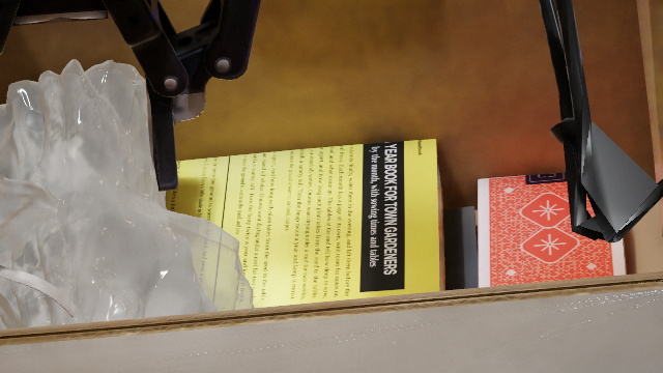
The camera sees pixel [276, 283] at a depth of 93.7 cm.
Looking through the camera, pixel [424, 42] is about 97.9 cm away.
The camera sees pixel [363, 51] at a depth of 98.4 cm.
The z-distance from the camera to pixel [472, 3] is 96.4 cm.
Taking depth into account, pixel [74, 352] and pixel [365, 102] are 43.2 cm apart.
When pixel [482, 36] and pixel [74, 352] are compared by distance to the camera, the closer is pixel [74, 352].
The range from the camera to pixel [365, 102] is 100.0 cm.
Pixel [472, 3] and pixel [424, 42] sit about 3.1 cm from each other.
